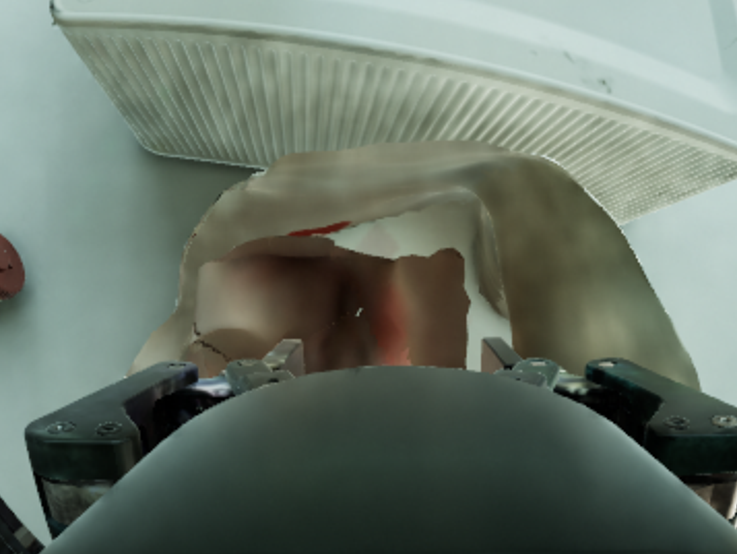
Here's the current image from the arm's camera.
<question>Depth to the point at (570, 133), please. (Unit: cm) Roughly is fine.</question>
<answer>20</answer>
<question>does the point at (91, 143) sit closer to the lens than the point at (634, 133) does
Write 1 for yes and 0 for no.</question>
<answer>0</answer>
<question>Guess how far the point at (285, 542) is from the lens. (Unit: cm) Roughly is fine.</question>
<answer>2</answer>
<question>How far away does the point at (405, 232) sit from the point where this was shot? (Unit: cm) Roughly is fine.</question>
<answer>32</answer>
<question>Q: distance between the point at (91, 143) and the point at (634, 133)? (Unit: cm) Roughly is fine.</question>
<answer>34</answer>
<question>How far does the camera sit from the point at (451, 282)? (Unit: cm) Roughly is fine.</question>
<answer>26</answer>
<question>Q: distance between the point at (570, 133) and the point at (451, 282)? (Unit: cm) Roughly is fine.</question>
<answer>10</answer>
<question>What's the camera's distance to the point at (676, 3)? (Unit: cm) Roughly is fine.</question>
<answer>18</answer>
